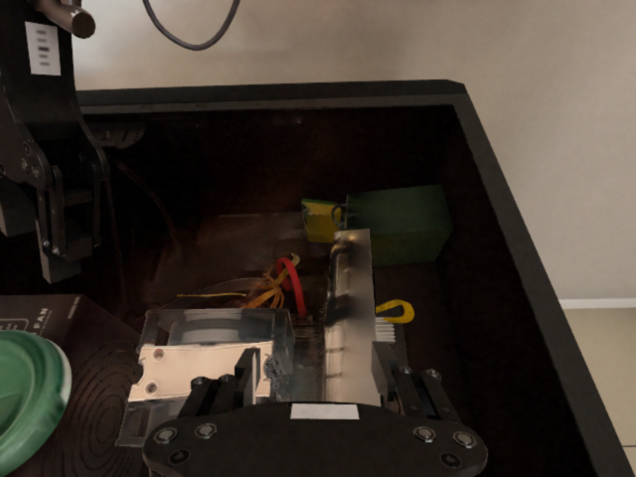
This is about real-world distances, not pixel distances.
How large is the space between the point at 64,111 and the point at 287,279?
29.2 centimetres

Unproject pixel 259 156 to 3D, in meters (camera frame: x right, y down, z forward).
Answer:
(-0.065, -0.091, 0.378)

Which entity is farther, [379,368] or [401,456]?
[379,368]

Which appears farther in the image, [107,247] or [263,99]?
[107,247]

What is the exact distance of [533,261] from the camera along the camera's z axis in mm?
226

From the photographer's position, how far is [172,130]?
1.126 feet

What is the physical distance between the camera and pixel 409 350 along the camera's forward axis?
36.2 centimetres

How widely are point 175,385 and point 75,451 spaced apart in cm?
8.2

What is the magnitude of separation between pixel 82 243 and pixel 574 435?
288 mm

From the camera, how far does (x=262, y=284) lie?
391 mm

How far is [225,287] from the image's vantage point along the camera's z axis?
38.8 centimetres

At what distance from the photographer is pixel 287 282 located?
0.39 m

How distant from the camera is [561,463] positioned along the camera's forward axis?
208mm

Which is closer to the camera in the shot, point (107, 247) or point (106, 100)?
point (106, 100)

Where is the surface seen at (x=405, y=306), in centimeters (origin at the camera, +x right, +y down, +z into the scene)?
(8.2, 6.4, 31.8)

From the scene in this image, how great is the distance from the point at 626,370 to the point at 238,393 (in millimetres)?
1490

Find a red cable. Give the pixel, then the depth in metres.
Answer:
(299,297), 0.330 metres

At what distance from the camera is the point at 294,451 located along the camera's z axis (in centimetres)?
8.6
